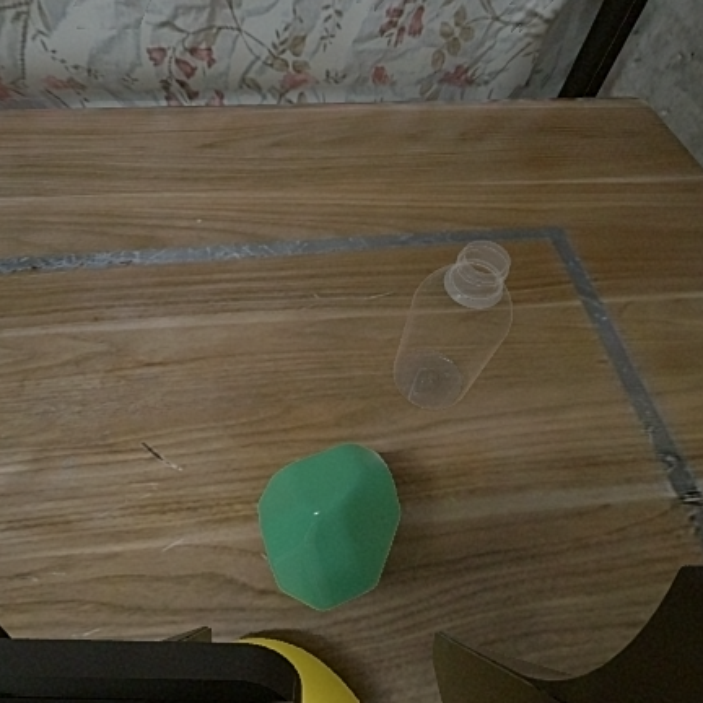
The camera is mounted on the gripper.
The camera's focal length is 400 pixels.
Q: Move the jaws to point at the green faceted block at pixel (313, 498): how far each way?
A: 0.7 centimetres left, 1.2 centimetres up
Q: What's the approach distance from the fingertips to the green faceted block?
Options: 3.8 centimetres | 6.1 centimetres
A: 6.1 centimetres
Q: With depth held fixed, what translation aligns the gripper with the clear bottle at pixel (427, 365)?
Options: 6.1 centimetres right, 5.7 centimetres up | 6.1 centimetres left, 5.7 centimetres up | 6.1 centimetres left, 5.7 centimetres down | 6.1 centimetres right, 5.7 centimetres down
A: 6.1 centimetres right, 5.7 centimetres up
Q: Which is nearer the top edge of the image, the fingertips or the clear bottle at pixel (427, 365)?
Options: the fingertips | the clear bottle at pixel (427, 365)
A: the clear bottle at pixel (427, 365)
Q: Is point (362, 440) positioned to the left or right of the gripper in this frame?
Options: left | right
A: right
